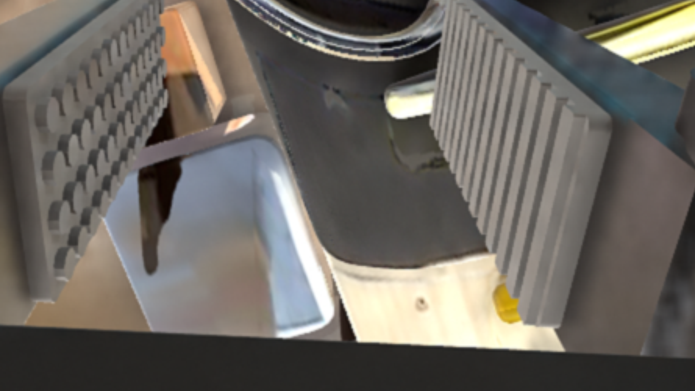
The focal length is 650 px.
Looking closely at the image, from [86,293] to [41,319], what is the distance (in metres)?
0.026

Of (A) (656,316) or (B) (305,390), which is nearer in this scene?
(B) (305,390)

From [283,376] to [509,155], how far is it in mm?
51

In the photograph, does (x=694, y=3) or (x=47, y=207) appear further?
(x=694, y=3)

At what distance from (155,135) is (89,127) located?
0.167m

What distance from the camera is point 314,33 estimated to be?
167mm

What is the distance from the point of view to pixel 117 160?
8.1 centimetres

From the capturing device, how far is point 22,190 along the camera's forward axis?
0.055m

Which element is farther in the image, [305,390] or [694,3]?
[694,3]

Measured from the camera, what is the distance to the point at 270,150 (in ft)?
0.779

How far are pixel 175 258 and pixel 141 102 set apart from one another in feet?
0.560

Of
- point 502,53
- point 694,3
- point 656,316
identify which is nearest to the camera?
point 656,316

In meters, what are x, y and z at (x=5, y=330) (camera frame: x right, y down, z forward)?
(-0.013, 0.005, 0.025)

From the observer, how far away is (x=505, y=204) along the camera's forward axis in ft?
0.241

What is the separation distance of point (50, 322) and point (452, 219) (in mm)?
201

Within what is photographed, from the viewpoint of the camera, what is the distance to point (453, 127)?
96mm

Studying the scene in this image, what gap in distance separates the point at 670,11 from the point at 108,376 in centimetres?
17.5

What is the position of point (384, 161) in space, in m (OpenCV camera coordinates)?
(0.011, -0.010, 0.195)

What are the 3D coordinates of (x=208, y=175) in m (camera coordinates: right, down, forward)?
(-0.052, -0.007, 0.239)

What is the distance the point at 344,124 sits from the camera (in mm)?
190

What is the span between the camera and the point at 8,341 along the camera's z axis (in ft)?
0.080

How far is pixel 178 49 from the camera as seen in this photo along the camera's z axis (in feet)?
0.712

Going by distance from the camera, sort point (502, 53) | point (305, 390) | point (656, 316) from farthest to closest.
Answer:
1. point (502, 53)
2. point (656, 316)
3. point (305, 390)
